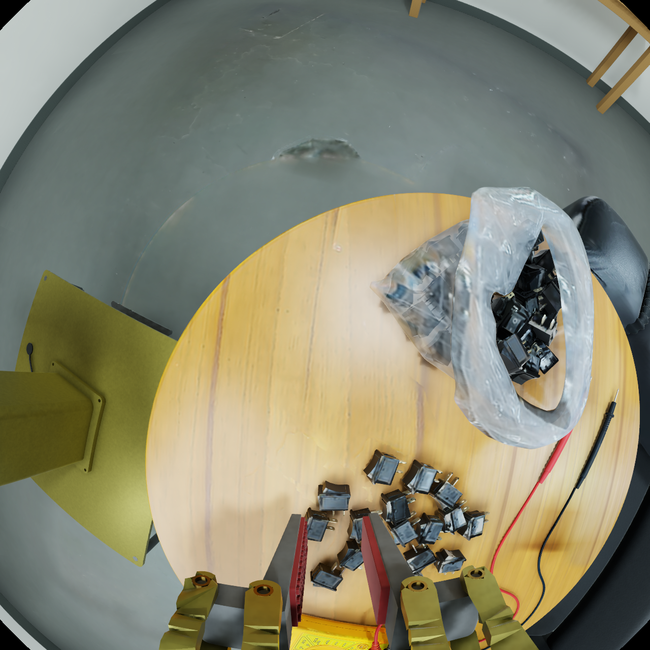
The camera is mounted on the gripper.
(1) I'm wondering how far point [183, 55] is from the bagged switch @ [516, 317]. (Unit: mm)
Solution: 1752
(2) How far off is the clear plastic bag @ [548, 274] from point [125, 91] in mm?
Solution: 1743
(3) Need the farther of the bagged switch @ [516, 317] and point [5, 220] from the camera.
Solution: point [5, 220]
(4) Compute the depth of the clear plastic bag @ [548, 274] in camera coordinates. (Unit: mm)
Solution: 184
